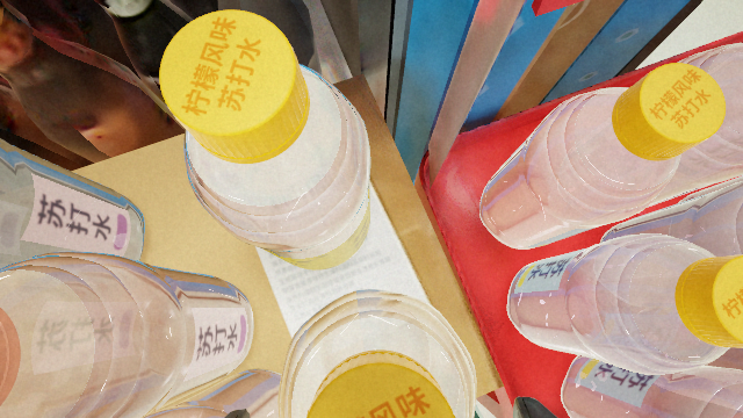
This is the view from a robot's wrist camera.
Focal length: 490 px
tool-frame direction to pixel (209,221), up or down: down
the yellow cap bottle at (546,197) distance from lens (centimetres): 23.0
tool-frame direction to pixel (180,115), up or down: up
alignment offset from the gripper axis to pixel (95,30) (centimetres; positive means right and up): [-20.2, +5.9]
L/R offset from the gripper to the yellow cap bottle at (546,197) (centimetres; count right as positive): +8.3
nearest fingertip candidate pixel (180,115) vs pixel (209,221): pixel (180,115)
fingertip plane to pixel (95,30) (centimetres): 31.2
